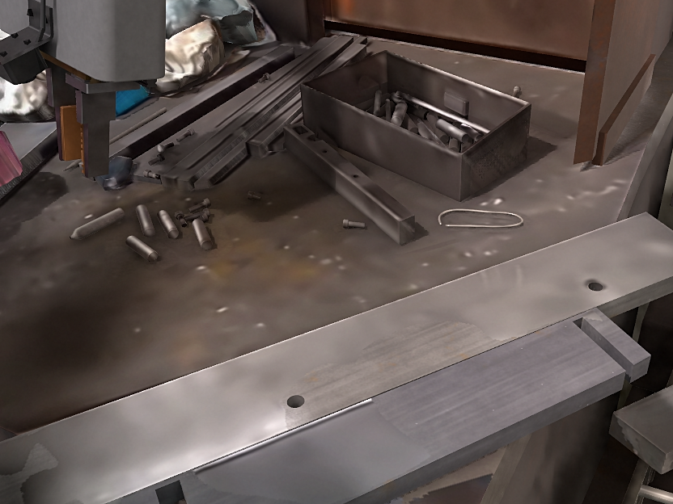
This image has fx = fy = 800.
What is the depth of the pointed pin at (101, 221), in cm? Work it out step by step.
Actual size ≈ 4.4 cm
Endpoints: (70, 238), (123, 211)
Size in pixels = √((123 - 70)² + (238 - 211)²) = 59 px
Depth = focal length · actual size / size in pixels = 800 · 4.4 / 59 = 59.7 cm
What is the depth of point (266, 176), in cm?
65.0
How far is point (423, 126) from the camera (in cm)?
69.6
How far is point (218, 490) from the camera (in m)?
0.383
